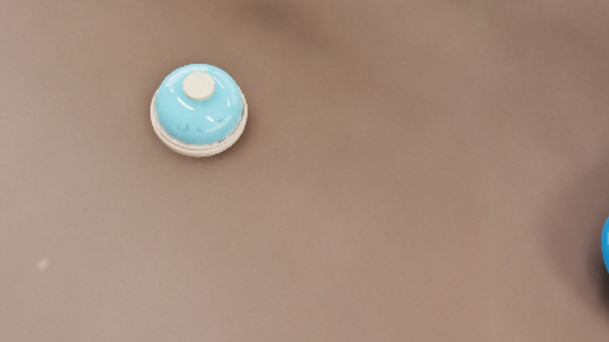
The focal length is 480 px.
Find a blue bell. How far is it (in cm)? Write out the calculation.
Pixel: (201, 104)
Edge pixels: (150, 110), (247, 110)
Size in the image = 247 - 150 = 97 px
Real size ~ 6.6 cm
Depth = focal length * real size / size in the image = 480 * 6.6 / 97 = 32.7 cm
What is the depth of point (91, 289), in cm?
27.6
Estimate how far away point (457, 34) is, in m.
0.40
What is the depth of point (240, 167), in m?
0.32
